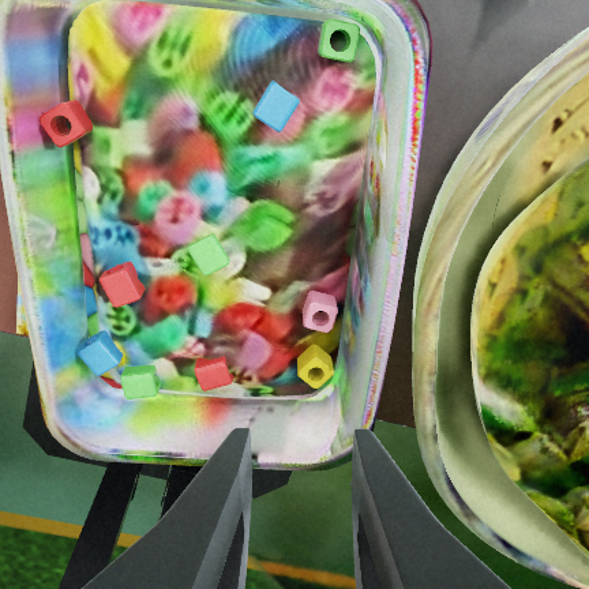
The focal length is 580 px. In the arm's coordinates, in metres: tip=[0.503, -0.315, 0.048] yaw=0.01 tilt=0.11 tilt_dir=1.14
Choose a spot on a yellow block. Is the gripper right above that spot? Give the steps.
Yellow block: at (310, 363)
Spot straight below the gripper: (290, 260)
Error right in the image ≈ 0.008 m
Error up in the image ≈ -0.039 m
Image right, in the arm's axes = (cos(yaw), sin(yaw)) = (cos(0.01), sin(0.01)) = (1.000, 0.010)
Image up, in the arm's axes = (-sin(yaw), cos(yaw)) = (-0.010, 1.000)
Move = error right × image right + error up × image up = 0.008 × (1.000, 0.010) + (-0.039) × (-0.010, 1.000) = (0.008, -0.039) m
Goal = tip + move = (0.503, -0.315) + (0.008, -0.039) = (0.511, -0.354) m
Length of the move = √(0.008² + (-0.039)²) = 0.040 m
Lined up (within 0.02 m)? 0.040 ≥ 0.02, so no
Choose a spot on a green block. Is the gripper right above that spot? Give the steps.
Green block: at (346, 30)
Spot straight below the gripper: (290, 260)
Error right in the image ≈ 0.017 m
Error up in the image ≈ 0.076 m
Image right, in the arm's axes = (cos(yaw), sin(yaw)) = (cos(0.01), sin(0.01)) = (1.000, 0.010)
Image up, in the arm's axes = (-sin(yaw), cos(yaw)) = (-0.010, 1.000)
Move = error right × image right + error up × image up = 0.017 × (1.000, 0.010) + 0.076 × (-0.010, 1.000) = (0.016, 0.076) m
Goal = tip + move = (0.503, -0.315) + (0.016, 0.076) = (0.519, -0.239) m
Length of the move = √(0.016² + 0.076²) = 0.078 m
Lined up (within 0.02 m)? 0.078 ≥ 0.02, so no
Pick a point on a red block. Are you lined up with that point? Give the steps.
Red block: at (124, 287)
Spot straight below the gripper: (290, 260)
Error right in the image ≈ -0.058 m
Error up in the image ≈ -0.007 m
Image right, in the arm's axes = (cos(yaw), sin(yaw)) = (cos(0.01), sin(0.01)) = (1.000, 0.010)
Image up, in the arm's axes = (-sin(yaw), cos(yaw)) = (-0.010, 1.000)
Move = error right × image right + error up × image up = -0.058 × (1.000, 0.010) + (-0.007) × (-0.010, 1.000) = (-0.058, -0.008) m
Goal = tip + move = (0.503, -0.315) + (-0.058, -0.008) = (0.445, -0.323) m
Length of the move = √((-0.058)² + (-0.008)²) = 0.059 m
Lined up (within 0.02 m)? 0.059 ≥ 0.02, so no
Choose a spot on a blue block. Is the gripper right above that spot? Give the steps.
Blue block: at (102, 359)
Spot straight below the gripper: (290, 260)
Error right in the image ≈ -0.069 m
Error up in the image ≈ -0.036 m
Image right, in the arm's axes = (cos(yaw), sin(yaw)) = (cos(0.01), sin(0.01)) = (1.000, 0.010)
Image up, in the arm's axes = (-sin(yaw), cos(yaw)) = (-0.010, 1.000)
Move = error right × image right + error up × image up = -0.069 × (1.000, 0.010) + (-0.036) × (-0.010, 1.000) = (-0.069, -0.037) m
Goal = tip + move = (0.503, -0.315) + (-0.069, -0.037) = (0.434, -0.352) m
Length of the move = √((-0.069)² + (-0.037)²) = 0.078 m
Lined up (within 0.02 m)? 0.078 ≥ 0.02, so no
